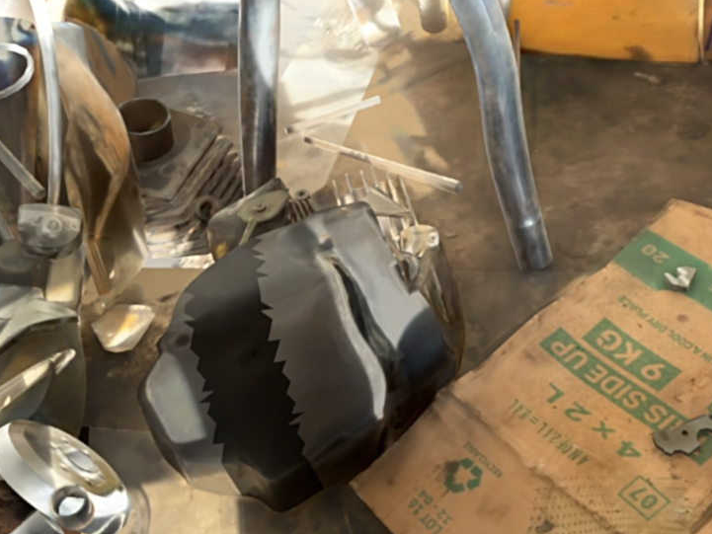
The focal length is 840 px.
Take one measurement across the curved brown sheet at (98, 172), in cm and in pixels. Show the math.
True size ≈ 34.7 cm
Edges: (60, 21), (127, 282)
Size in the image = √((127 - 60)² + (282 - 21)²) = 269 px
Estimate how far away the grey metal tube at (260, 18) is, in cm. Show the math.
True size ≈ 4.9 cm
Edges: (238, 17), (280, 19)
Size in the image = √((280 - 238)² + (19 - 17)²) = 42 px
Depth = focal length × true size / size in the image = 840 × 4.9 / 42 = 98.0 cm
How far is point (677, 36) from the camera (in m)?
1.209
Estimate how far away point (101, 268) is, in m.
1.077
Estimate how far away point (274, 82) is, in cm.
106.5
